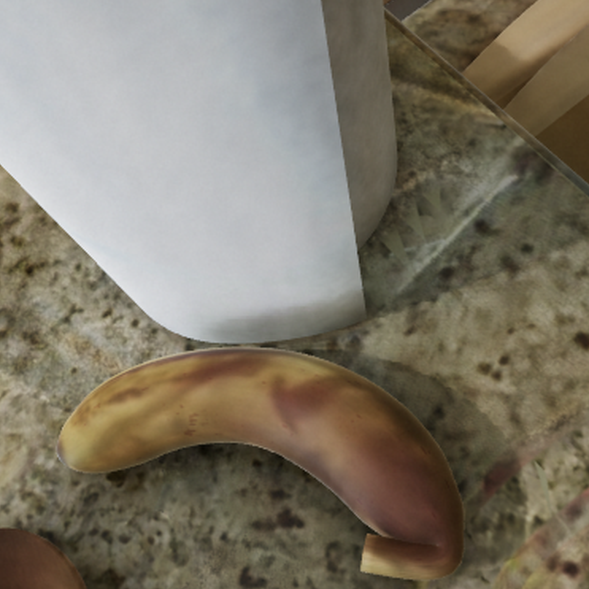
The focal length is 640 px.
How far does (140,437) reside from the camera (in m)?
0.239

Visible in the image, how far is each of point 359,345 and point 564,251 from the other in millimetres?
95

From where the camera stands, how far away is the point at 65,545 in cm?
25.4

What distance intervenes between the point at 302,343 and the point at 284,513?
73 millimetres

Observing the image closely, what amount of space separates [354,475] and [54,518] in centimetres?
13.4

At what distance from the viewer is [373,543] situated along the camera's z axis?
0.200 m

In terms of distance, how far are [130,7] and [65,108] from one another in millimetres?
34

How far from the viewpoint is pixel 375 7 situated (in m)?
0.226

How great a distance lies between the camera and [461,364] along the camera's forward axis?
0.834ft

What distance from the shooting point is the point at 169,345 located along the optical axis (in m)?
0.289

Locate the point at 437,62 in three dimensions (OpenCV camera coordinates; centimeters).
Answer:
(7.1, -10.8, 33.1)

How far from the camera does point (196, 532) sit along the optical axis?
0.803ft

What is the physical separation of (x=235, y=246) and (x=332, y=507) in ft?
0.343

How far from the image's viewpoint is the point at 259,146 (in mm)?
176

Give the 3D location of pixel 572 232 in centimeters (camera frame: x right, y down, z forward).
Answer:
(11.9, -2.5, 27.2)

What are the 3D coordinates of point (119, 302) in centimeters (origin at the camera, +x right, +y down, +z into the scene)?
(-7.8, 0.6, 30.5)

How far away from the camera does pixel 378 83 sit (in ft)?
0.803

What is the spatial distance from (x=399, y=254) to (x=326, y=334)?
0.048m
